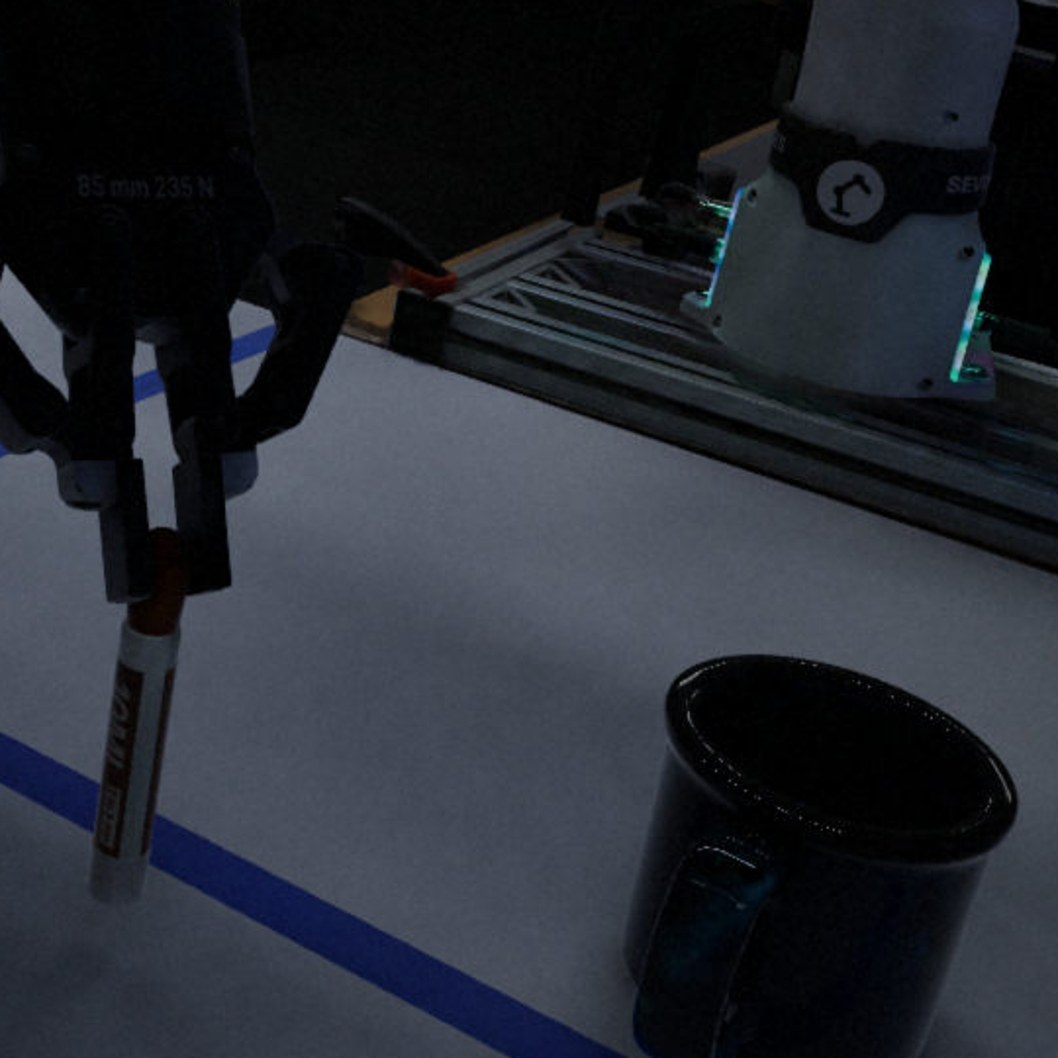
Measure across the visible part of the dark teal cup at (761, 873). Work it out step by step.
True span ≈ 9.6 cm
Edges: (640, 851), (971, 911)
Span in pixels = sqrt((971 - 640)^2 + (911 - 851)^2) = 336 px
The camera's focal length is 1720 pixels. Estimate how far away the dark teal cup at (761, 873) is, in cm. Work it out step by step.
Distance from the camera = focal length * true span / span in pixels = 1720 * 9.6 / 336 = 49.1 cm
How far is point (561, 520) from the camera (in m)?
0.876
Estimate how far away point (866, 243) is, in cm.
95.0
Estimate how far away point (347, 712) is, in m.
0.673
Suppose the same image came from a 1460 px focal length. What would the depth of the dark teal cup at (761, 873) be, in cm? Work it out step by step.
Distance from the camera = focal length * true span / span in pixels = 1460 * 9.6 / 336 = 41.7 cm
